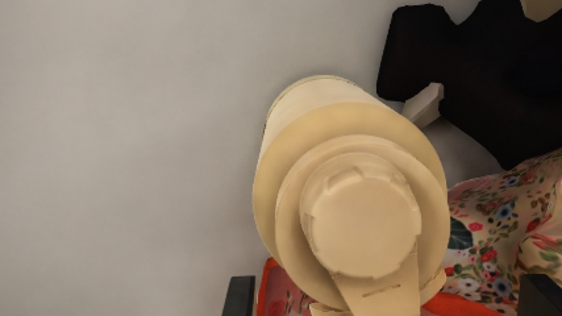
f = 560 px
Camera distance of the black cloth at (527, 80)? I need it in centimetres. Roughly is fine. Measured from the camera, the black cloth at (527, 80) is 37 centimetres away.
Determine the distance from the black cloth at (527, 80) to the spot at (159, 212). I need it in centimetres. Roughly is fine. The 3D distance between the black cloth at (527, 80) and the spot at (159, 212) comes to 29 centimetres.
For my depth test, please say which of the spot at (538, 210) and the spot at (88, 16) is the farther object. Comparing the spot at (88, 16) and the spot at (538, 210), the more distant object is the spot at (88, 16).
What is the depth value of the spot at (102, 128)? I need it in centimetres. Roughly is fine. The photo places the spot at (102, 128) at a depth of 44 centimetres.
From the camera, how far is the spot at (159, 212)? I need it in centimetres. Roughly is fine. The spot at (159, 212) lies at roughly 46 centimetres from the camera.
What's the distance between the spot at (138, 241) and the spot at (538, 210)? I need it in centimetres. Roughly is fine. In the real scene, the spot at (138, 241) and the spot at (538, 210) are separated by 30 centimetres, point to point.
